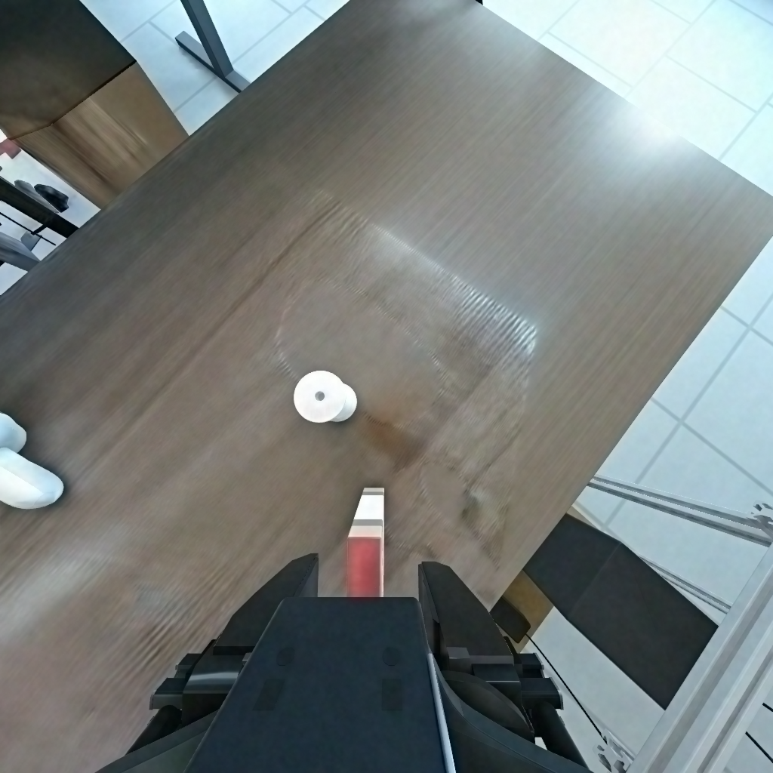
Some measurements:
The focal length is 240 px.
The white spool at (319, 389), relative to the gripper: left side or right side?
Left
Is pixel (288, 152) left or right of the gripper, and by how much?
Left 8.1 cm
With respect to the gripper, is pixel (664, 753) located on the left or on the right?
Right
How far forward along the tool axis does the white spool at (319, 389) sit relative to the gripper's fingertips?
1.9 cm
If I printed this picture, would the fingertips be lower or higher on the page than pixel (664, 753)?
Higher
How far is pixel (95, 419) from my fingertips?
24.0 cm
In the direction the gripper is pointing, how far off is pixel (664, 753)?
8.7 cm
